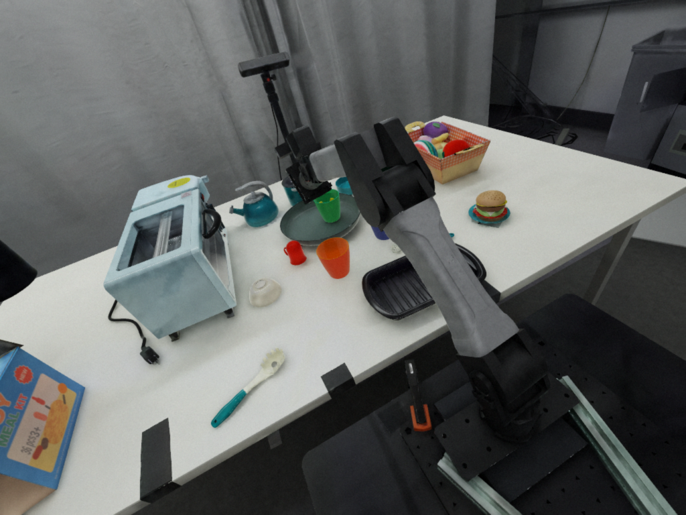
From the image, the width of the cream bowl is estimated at 2.9 in.
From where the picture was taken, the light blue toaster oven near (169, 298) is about 24.2 in away.
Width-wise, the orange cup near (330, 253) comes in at 2.8 in.
